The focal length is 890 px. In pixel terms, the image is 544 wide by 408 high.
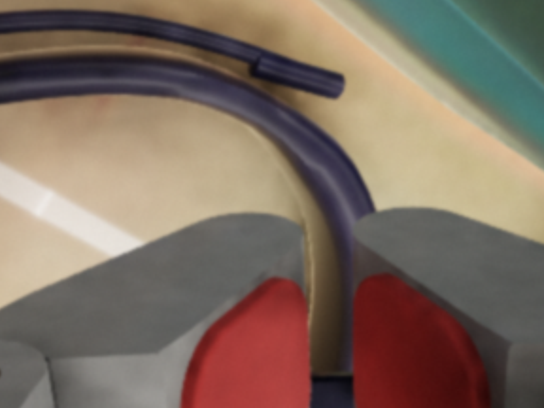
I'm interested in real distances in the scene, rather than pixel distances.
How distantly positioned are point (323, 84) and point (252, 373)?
4.19 inches

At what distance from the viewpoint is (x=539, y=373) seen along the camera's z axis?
0.345 ft

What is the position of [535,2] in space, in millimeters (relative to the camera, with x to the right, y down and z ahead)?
(76, -58, 258)

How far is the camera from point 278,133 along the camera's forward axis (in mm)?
210

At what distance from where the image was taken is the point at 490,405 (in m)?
0.109

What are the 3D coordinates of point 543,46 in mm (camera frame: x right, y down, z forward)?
(80, -46, 264)

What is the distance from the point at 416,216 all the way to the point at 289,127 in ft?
0.244

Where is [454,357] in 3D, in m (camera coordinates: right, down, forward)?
(0.023, 0.019, 0.111)

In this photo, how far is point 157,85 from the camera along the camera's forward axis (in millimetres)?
197

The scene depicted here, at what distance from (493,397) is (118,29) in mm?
120

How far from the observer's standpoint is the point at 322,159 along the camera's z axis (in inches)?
8.50

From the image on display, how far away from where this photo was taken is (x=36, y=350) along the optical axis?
10.5 centimetres

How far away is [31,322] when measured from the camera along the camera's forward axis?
11.4cm

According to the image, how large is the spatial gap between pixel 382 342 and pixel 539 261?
0.025 m

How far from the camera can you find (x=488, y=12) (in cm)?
25.4

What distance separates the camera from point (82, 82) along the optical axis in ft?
0.629
